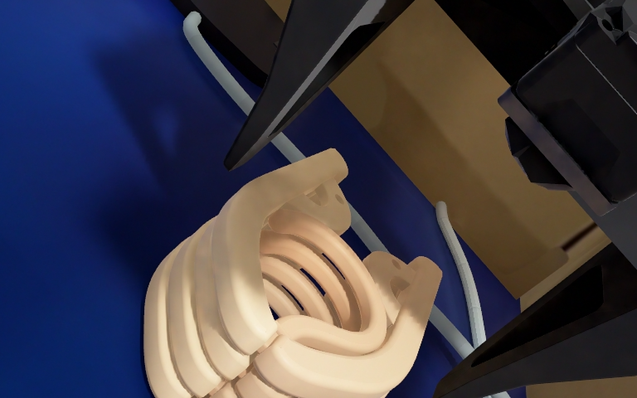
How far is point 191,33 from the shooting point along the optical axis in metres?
0.377

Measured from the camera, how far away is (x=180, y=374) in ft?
0.694

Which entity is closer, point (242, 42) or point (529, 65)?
point (529, 65)

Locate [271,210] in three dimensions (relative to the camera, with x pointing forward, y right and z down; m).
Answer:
(0.250, -0.014, 0.003)

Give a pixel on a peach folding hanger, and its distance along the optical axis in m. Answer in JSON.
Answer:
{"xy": [299, 360], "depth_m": 0.206}

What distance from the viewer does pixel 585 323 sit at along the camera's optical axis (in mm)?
216

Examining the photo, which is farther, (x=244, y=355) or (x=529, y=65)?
(x=529, y=65)

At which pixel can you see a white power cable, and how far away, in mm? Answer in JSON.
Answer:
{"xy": [192, 21], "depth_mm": 383}

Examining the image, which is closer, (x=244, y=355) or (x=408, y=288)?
(x=244, y=355)

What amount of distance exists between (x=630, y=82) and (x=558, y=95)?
0.036ft

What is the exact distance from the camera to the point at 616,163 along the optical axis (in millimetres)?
131

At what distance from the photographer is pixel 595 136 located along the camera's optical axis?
13.1 centimetres

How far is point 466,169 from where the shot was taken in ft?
1.570

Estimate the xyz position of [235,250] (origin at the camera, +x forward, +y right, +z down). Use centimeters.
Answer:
(21.8, -2.1, 1.3)

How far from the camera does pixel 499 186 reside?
1.561ft

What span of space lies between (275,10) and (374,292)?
0.262m

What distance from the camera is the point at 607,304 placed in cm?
21.7

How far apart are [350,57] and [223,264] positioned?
78 mm
